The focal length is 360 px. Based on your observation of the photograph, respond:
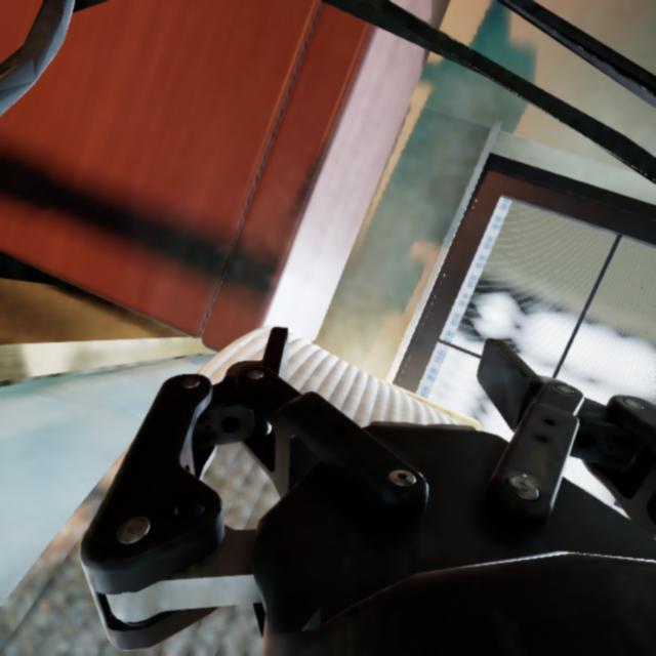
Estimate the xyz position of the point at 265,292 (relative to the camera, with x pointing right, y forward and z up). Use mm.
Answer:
(-63, 361, 36)

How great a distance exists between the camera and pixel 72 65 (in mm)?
391

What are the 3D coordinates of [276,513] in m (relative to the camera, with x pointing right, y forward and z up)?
(-0.010, 0.070, -0.036)

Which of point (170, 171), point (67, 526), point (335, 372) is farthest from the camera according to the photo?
point (170, 171)

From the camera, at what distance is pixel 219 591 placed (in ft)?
0.217

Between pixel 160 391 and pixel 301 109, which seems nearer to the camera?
pixel 160 391

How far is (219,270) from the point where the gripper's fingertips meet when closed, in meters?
0.254

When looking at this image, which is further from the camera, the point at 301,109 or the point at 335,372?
the point at 301,109

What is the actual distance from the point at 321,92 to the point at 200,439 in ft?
1.165

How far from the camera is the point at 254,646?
117 mm

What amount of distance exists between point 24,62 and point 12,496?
0.682 feet

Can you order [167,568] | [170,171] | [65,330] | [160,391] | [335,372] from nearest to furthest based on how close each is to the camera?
[167,568] → [160,391] → [335,372] → [65,330] → [170,171]

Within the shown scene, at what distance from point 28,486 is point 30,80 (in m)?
0.210

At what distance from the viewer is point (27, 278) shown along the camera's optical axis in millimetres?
758

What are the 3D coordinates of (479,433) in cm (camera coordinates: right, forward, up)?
(4.1, 9.6, -2.9)

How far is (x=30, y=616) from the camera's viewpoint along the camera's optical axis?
4.40 inches

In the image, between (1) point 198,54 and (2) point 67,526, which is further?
(1) point 198,54

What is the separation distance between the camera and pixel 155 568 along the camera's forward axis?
6.1 cm

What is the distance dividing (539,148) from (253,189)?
810 millimetres

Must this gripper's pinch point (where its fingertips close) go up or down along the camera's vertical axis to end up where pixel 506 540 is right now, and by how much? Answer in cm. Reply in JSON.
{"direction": "down", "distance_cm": 3.5}

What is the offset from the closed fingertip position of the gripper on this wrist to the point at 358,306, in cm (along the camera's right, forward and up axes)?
(5.1, 73.8, 5.9)

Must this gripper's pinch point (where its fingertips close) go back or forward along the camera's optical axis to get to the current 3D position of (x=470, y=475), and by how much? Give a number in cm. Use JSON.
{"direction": "back", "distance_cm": 8.9}

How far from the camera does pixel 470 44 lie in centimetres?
85.2

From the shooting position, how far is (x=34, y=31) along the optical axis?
0.267 feet

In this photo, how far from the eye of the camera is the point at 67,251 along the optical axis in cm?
39.9

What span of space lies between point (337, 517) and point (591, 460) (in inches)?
3.70

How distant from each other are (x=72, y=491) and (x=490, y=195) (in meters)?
1.051
